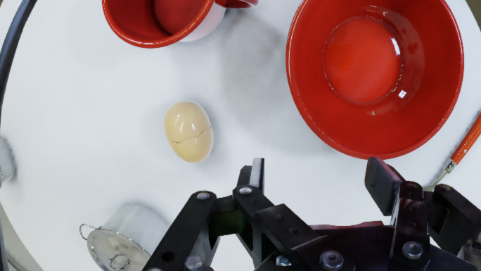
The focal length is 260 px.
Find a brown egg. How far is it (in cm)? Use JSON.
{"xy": [186, 115], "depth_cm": 22.1}
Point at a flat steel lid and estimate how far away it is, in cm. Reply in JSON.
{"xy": [128, 254], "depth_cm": 23.9}
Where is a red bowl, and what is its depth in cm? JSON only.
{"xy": [392, 101], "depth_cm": 23.5}
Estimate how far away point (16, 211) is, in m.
0.342
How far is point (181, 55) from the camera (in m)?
0.245
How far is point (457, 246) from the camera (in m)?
0.080
